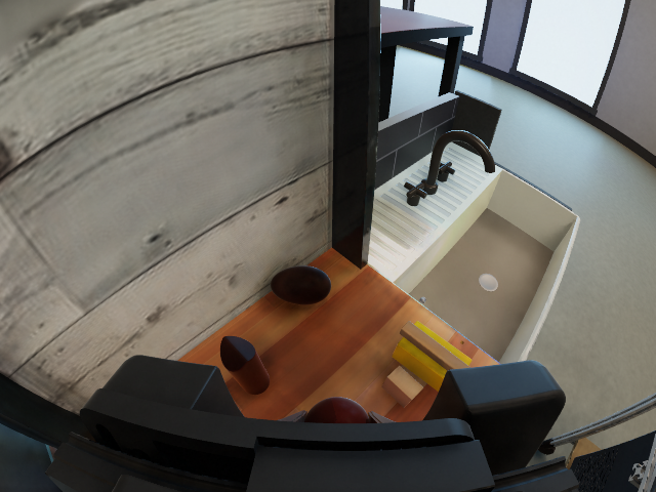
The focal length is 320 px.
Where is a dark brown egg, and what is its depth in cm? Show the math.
Position in the image: (310, 285)
Opposite edges: (270, 285), (331, 285)
Span in the image = 331 − 270 = 61 px
Real span ≈ 5.8 cm
Depth = focal length × real span ÷ span in the image = 320 × 5.8 ÷ 61 = 30.4 cm
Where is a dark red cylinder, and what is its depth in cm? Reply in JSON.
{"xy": [254, 376], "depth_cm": 22.2}
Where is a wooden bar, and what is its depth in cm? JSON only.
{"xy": [439, 357], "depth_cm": 22.4}
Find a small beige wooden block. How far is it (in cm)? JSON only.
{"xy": [409, 390], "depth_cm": 22.8}
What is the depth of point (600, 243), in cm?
110.6
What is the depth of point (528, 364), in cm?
4.5
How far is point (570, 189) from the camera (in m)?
1.374
